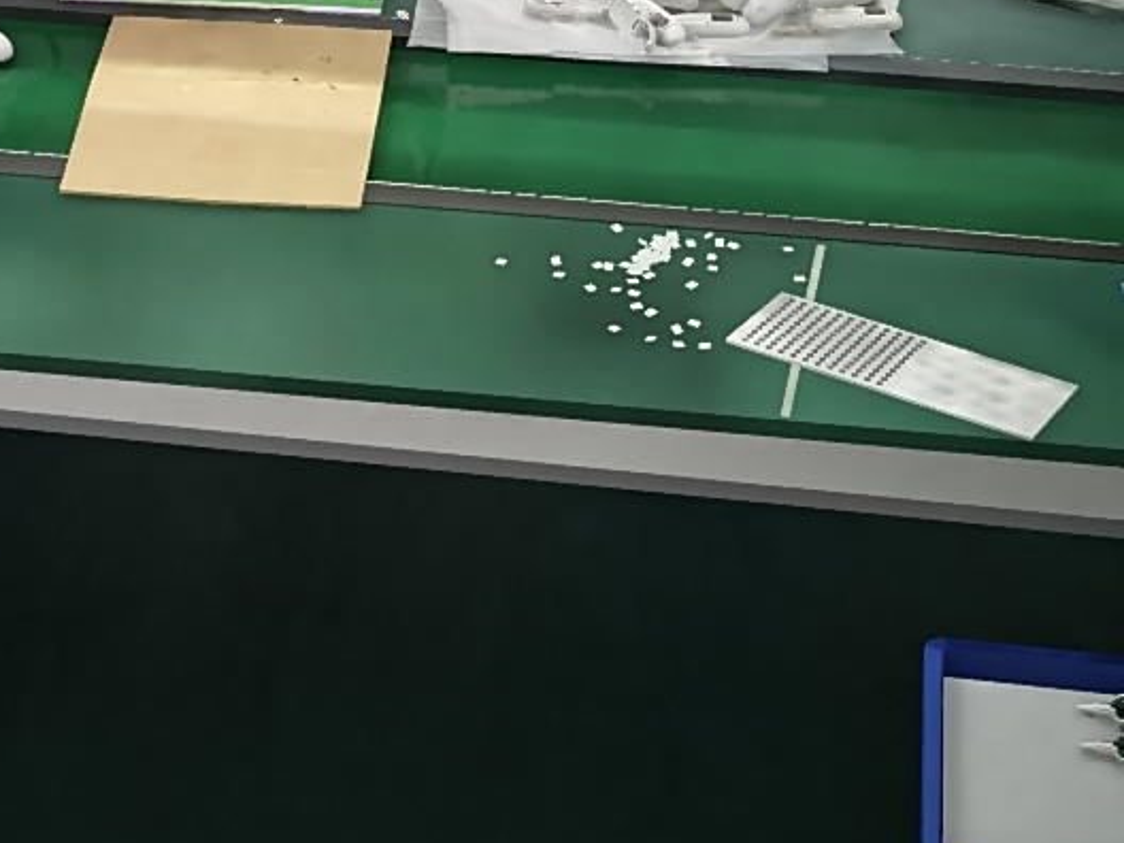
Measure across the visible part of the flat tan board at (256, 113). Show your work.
Physical span ≈ 30.7 cm
Edges: (85, 102), (376, 121)
Span in the image = sqrt((376 - 85)^2 + (121 - 102)^2) = 292 px
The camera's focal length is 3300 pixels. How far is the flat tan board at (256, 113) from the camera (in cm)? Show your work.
Distance = focal length * physical span / span in the image = 3300 * 30.7 / 292 = 347.0 cm
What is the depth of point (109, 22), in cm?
363.3
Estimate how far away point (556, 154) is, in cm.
340.2
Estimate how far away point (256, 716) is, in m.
3.77
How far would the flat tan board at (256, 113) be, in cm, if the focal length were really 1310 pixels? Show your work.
Distance = focal length * physical span / span in the image = 1310 * 30.7 / 292 = 137.7 cm
